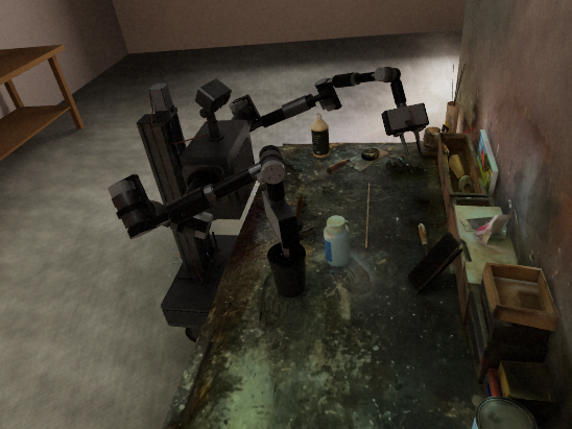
Along the viewing direction, how far away is the long wooden box at x=468, y=148?
(1) 81 cm (2) 157 cm
2
What is the depth value of the black phone at x=419, y=276?
(1) 120 cm (2) 185 cm
1
What's the distance from my viewpoint to the small wooden box at x=510, y=286?
(1) 170 cm (2) 309 cm (3) 51 cm (4) 93 cm
4
What's the depth of pixel x=151, y=130 in this frame?
(1) 100 cm (2) 166 cm (3) 276 cm
2
